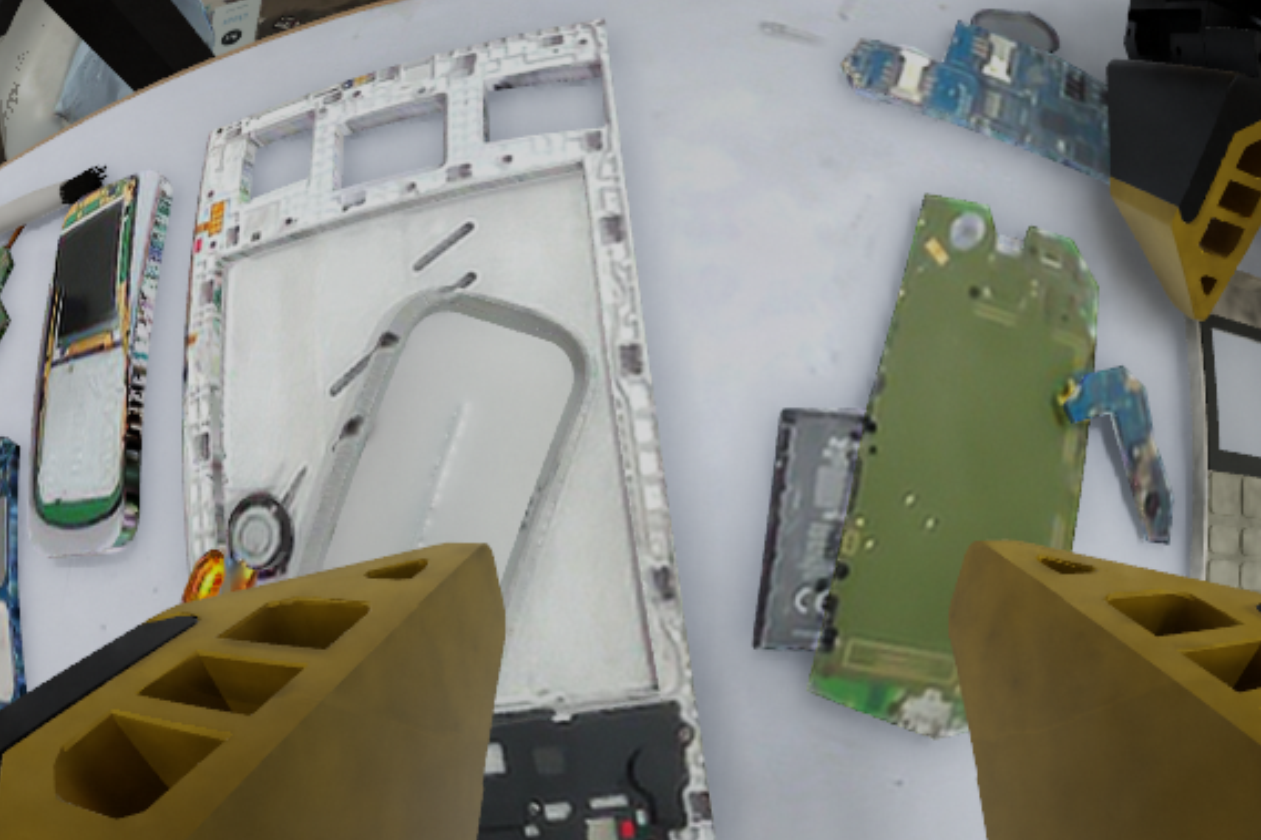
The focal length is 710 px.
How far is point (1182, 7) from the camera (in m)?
0.112
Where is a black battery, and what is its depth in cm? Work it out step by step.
Pixel: (803, 486)
Endpoints: (793, 651), (822, 408)
Apparent size = sqrt((822 - 793)^2 + (651 - 408)^2) = 245 px
Real size: about 5.3 cm
Distance from the camera = focal length * real size / apparent size = 710 * 5.3 / 245 = 15.4 cm
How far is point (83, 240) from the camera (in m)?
0.159
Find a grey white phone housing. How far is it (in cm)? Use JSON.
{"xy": [384, 373], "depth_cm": 15.4}
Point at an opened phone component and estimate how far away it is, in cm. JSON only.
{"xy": [114, 362], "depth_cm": 15.3}
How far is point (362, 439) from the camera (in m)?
0.153
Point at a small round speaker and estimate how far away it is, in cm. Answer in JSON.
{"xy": [253, 541], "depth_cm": 14.7}
